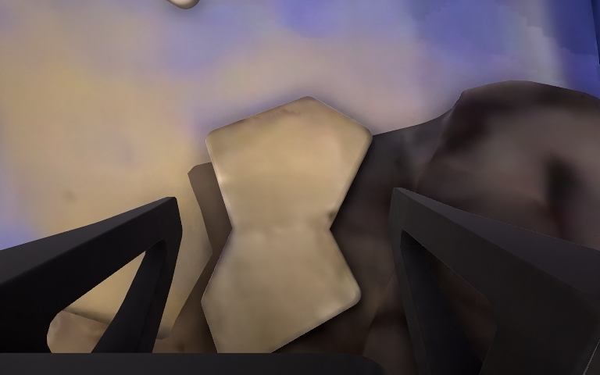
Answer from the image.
[INFO] Up/down to aim the gripper at point [280, 76] (camera frame): up
[INFO] TCP line-up move for point [577, 79]: 10.2cm right, then 3.3cm up
[INFO] TCP correction for point [325, 76]: 1.4cm right, then 3.2cm up
